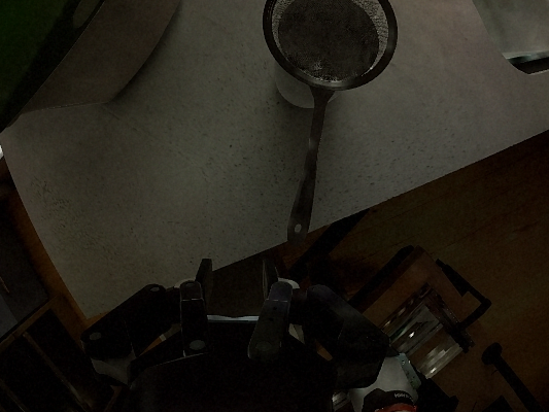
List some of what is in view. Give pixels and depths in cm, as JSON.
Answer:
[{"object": "bin", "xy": [62, 56], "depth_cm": 16.5}, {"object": "mesh strainer", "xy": [307, 187], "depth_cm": 22.7}]

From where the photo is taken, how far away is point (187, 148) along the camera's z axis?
37.0cm

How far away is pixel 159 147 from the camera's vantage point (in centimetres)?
36.9

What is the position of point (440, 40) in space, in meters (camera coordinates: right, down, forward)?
(0.244, -0.246, 0.337)

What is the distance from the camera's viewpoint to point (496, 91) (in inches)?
13.74

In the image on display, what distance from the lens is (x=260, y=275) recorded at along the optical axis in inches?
22.66

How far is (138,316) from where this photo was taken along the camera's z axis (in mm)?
125

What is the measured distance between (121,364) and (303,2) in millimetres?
264

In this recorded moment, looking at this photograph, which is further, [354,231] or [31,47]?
[354,231]

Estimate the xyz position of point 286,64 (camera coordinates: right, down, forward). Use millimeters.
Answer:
(11, -104, 198)

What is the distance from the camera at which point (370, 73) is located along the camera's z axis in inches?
7.81

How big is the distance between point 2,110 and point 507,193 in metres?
1.916

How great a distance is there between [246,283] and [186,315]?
47.6 centimetres

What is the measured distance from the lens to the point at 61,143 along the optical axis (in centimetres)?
36.2

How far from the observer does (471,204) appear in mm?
1318

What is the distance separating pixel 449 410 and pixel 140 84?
0.908 m

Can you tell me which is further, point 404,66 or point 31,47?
point 404,66

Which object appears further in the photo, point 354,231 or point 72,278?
point 354,231
